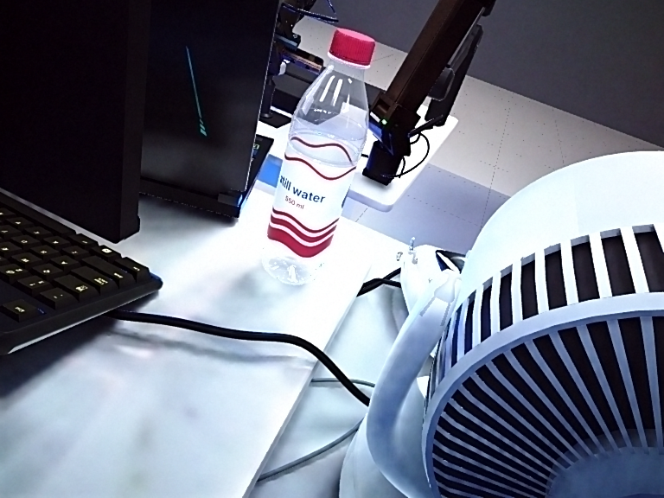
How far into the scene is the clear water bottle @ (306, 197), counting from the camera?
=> approx. 0.384 metres
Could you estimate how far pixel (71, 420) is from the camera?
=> approx. 0.280 metres
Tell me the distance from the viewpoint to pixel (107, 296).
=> approx. 0.325 metres
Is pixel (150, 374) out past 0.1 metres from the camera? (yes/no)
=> yes
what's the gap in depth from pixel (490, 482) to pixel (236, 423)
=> approx. 0.110 metres
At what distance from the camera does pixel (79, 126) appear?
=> approx. 0.193 metres
